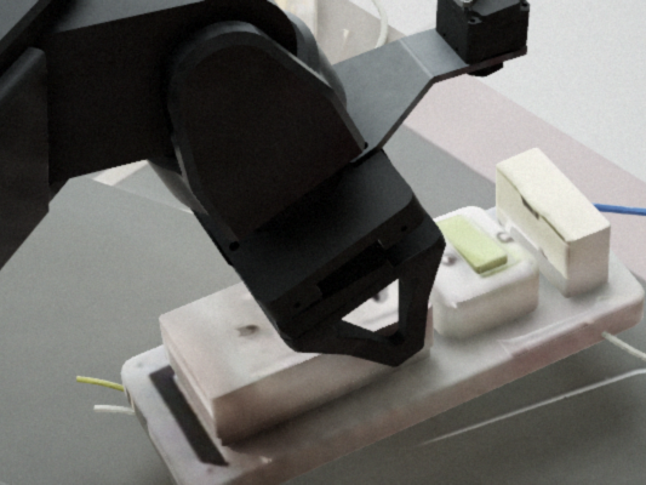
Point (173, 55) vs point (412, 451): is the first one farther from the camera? nope
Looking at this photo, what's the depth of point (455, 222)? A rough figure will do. 82 cm
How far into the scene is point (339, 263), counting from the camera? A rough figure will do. 70 cm
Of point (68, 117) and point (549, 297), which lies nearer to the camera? point (68, 117)
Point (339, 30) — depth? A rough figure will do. 104 cm
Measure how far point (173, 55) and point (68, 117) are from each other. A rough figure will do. 4 cm
